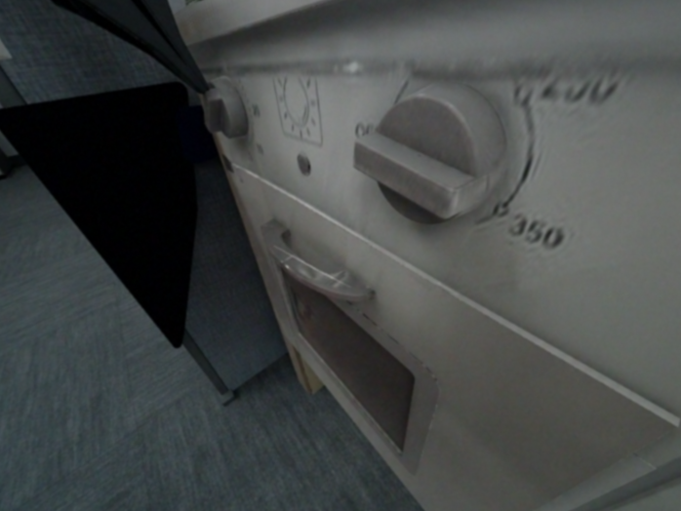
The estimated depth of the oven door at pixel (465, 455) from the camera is 166 mm.
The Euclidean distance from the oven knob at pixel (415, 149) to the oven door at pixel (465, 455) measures 182 mm.
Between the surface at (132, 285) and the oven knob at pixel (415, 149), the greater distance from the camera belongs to the surface at (132, 285).
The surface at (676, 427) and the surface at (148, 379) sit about 857 mm from each other.
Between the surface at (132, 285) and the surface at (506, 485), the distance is 454 mm.
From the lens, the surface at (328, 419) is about 560 mm away.
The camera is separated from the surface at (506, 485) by 146 mm.
